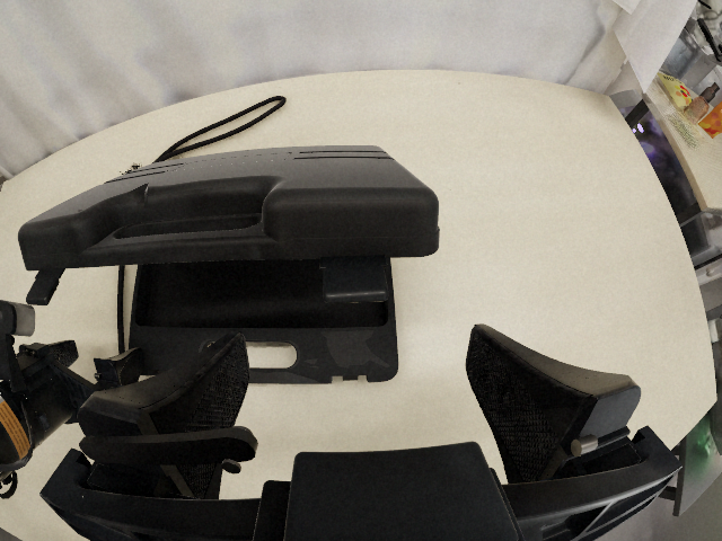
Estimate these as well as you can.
Which way must you shift to be aligned with the black case at pixel [319, 245]: left or right?
Answer: left
Distance between end-effector fingertips and the black cord at pixel [120, 315] in inches? Just the number.
Answer: 12.7
What's the planar correction from the current tool axis to the surface at [296, 37] in inches? Just the number. Count right and down as positive.
Answer: [-3.0, -10.7]
Which way is the surface at [174, 230], left or right of the gripper jaws?
Answer: left
From the fingertips, how far forward (along the gripper axis) is the black case at pixel [319, 245] in inches? Just the number.
Answer: 1.1
Along the line the hand is pointing, how far ahead of the fingertips does the surface at [296, 37] lie in inches? Just the number.
Answer: 13.5
If I wanted my jaws lined up with the surface at [315, 287], how far would I slide sideways in inches? Just the number. Use signs: + is right.
Answer: -1.4
What's the range from the camera to the surface at [174, 230] in inches? Just the number.
Answer: 6.5
